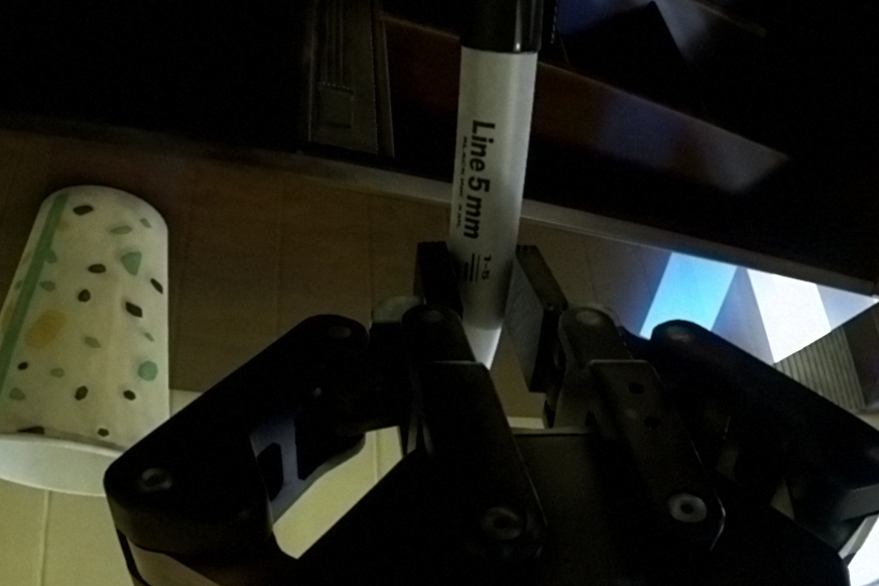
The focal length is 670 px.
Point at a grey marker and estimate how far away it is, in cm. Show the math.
Position in the image: (484, 150)
Edges: (451, 205), (520, 211)
Apparent span = √((520 - 451)² + (211 - 205)²) = 69 px
Physical span ≈ 1.6 cm
Depth = focal length × physical span / apparent span = 670 × 1.6 / 69 = 15.5 cm
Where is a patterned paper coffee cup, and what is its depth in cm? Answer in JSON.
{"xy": [99, 276], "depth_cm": 23.5}
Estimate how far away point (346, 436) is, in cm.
12.7
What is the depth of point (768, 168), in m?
0.445
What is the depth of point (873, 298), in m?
0.379
